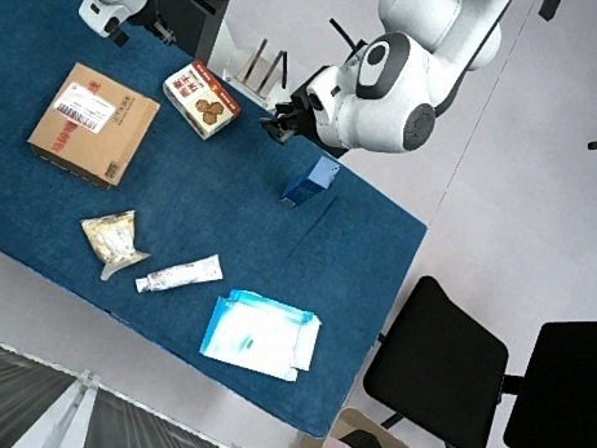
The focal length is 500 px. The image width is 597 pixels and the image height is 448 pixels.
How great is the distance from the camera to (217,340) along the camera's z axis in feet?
3.501

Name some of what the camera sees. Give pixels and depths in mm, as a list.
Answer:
- blue flattened carton (248, 335): 1093 mm
- brown cardboard box (116, 120): 1023 mm
- cookie box (188, 97): 1116 mm
- snack bag (116, 229): 1014 mm
- white squeeze tube (195, 269): 1074 mm

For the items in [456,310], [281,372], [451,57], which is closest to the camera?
[451,57]

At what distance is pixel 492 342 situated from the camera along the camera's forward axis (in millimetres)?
1614

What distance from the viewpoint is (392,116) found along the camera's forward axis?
731mm

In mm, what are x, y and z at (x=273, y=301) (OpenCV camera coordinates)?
(-58, 176, 1130)

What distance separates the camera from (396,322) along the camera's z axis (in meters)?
1.543

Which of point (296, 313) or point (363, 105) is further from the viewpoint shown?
point (296, 313)

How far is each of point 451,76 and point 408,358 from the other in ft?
3.082

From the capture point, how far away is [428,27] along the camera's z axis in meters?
0.956

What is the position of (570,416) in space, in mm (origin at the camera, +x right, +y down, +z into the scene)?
(689, 489, 1292)

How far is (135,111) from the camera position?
3.412ft

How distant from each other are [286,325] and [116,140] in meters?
0.541

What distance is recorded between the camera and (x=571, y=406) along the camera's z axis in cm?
130.7

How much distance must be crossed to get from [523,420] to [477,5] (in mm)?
1135

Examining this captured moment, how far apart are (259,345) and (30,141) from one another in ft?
2.056

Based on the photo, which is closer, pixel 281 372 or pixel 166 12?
pixel 281 372

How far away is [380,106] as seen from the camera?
2.453ft
